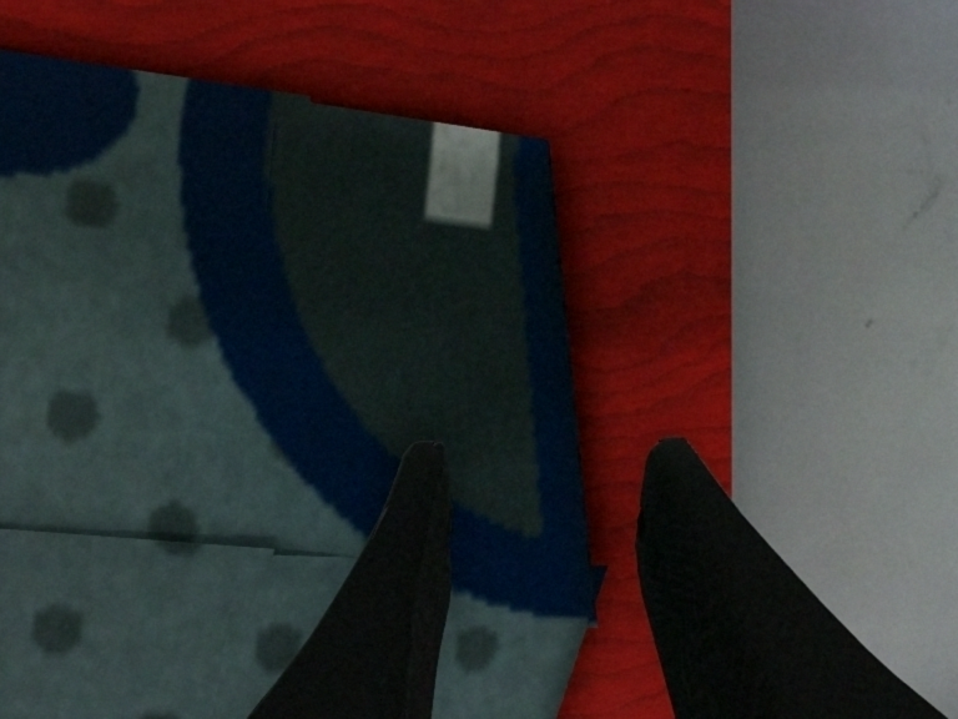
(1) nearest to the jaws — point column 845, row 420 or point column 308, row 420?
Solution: point column 308, row 420
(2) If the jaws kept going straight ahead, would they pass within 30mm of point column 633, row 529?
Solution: no
